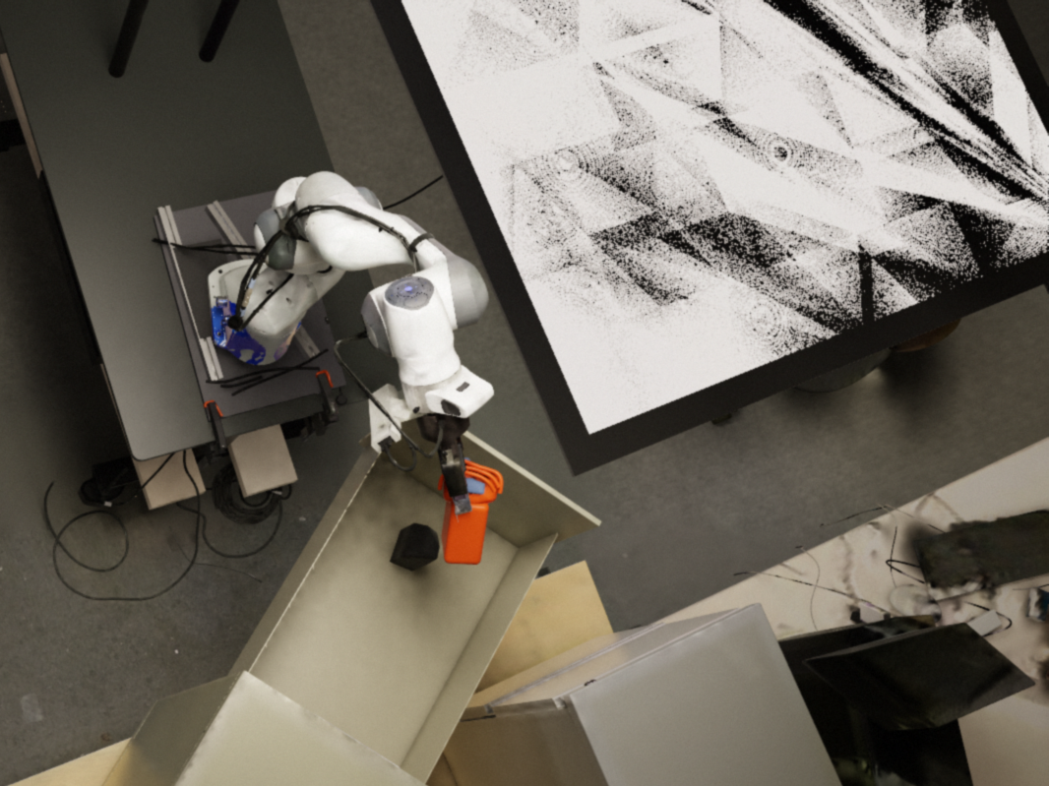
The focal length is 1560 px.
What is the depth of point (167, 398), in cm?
313.7
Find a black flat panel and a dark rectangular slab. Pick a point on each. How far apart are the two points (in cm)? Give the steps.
Black flat panel: at (928, 684), depth ≈ 296.9 cm
Dark rectangular slab: at (956, 554), depth ≈ 371.4 cm
Offset across the image ≈ 35.5 cm
Depth offset = 371.4 − 296.9 = 74.5 cm
Straight-line distance = √(offset across the image² + depth offset²) = √(35.5² + 74.5²) = 82.5 cm
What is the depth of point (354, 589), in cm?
257.3
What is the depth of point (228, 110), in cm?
333.1
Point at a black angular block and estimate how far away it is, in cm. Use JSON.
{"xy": [409, 552], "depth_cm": 252.8}
